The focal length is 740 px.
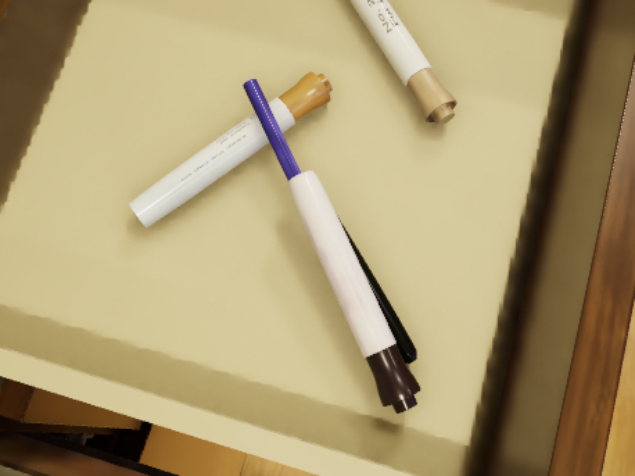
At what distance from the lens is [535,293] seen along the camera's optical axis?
0.337 metres

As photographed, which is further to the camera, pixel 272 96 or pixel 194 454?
pixel 194 454

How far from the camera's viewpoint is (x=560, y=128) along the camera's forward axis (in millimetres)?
388

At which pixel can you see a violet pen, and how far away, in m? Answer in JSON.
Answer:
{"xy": [286, 151], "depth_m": 0.366}

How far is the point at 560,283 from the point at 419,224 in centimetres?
9.7

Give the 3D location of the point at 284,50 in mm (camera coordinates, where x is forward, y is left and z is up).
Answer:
(405, 18, 102)

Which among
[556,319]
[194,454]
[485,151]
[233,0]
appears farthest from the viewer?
[194,454]

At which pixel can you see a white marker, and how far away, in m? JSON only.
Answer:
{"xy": [401, 50], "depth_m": 0.384}

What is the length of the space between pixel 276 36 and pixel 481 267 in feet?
0.547

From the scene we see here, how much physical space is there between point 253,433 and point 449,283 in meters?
0.134

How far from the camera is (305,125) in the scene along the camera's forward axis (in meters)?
0.393

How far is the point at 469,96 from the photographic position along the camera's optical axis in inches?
15.53

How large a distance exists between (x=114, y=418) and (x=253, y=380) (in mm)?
195

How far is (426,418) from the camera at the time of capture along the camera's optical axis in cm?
35.2

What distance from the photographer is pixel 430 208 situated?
1.242ft

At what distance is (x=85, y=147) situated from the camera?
0.394 m

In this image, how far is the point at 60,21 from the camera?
0.414 m

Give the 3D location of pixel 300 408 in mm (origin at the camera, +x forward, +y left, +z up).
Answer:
(355, 8, -81)
